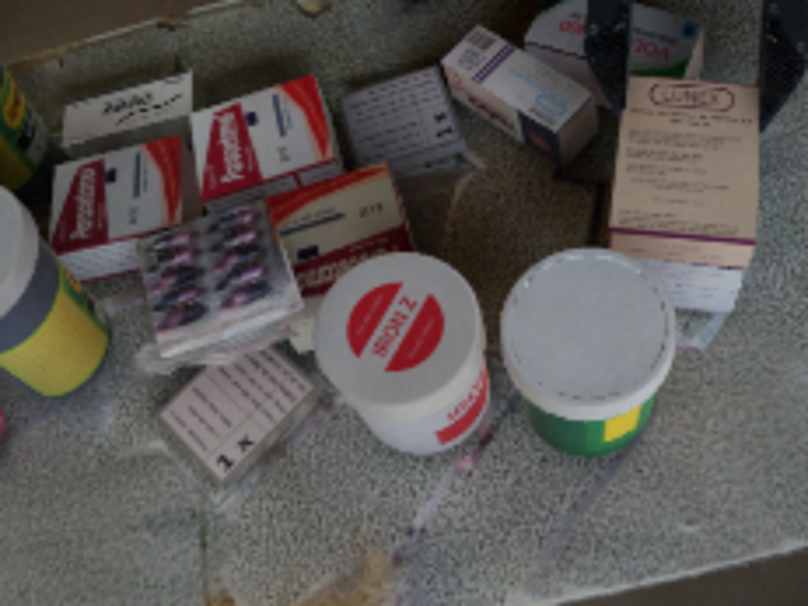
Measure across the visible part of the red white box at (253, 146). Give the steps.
True size ≈ 9.0 cm
Edge pixels: (196, 164), (331, 123)
Apparent size = sqrt((331 - 196)^2 + (164 - 123)^2) = 141 px
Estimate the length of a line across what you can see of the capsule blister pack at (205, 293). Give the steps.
True size ≈ 8.6 cm
Edge pixels: (150, 314), (290, 262)
Apparent size = sqrt((290 - 150)^2 + (314 - 262)^2) = 149 px
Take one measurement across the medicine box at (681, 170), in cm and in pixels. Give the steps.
True size ≈ 7.5 cm
Edge pixels: (615, 164), (758, 177)
Apparent size = sqrt((758 - 615)^2 + (177 - 164)^2) = 144 px
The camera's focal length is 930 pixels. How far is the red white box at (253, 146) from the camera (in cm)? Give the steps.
Distance = focal length * true size / apparent size = 930 * 9.0 / 141 = 59.4 cm
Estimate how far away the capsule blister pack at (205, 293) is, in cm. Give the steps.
Distance = focal length * true size / apparent size = 930 * 8.6 / 149 = 53.7 cm
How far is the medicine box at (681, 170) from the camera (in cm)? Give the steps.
Distance = focal length * true size / apparent size = 930 * 7.5 / 144 = 48.4 cm
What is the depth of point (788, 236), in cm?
52.7
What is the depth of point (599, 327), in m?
0.418
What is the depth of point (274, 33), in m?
0.691
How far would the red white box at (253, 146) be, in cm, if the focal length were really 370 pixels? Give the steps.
Distance = focal length * true size / apparent size = 370 * 9.0 / 141 = 23.6 cm
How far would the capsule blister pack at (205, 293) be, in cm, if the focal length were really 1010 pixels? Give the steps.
Distance = focal length * true size / apparent size = 1010 * 8.6 / 149 = 58.3 cm
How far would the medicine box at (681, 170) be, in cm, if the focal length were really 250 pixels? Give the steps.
Distance = focal length * true size / apparent size = 250 * 7.5 / 144 = 13.0 cm
